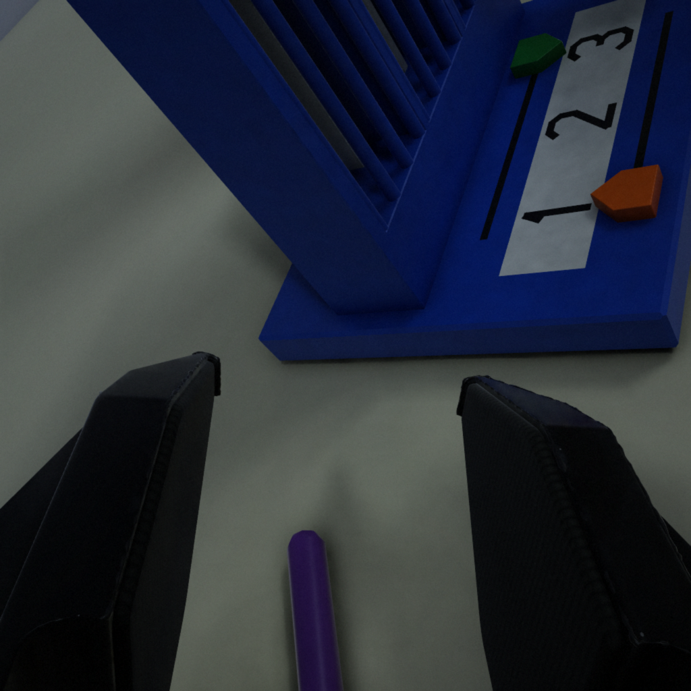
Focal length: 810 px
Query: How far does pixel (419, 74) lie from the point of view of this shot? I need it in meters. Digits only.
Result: 0.195
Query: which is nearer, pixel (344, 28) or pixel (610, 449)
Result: pixel (610, 449)
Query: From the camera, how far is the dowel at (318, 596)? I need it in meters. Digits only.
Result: 0.166
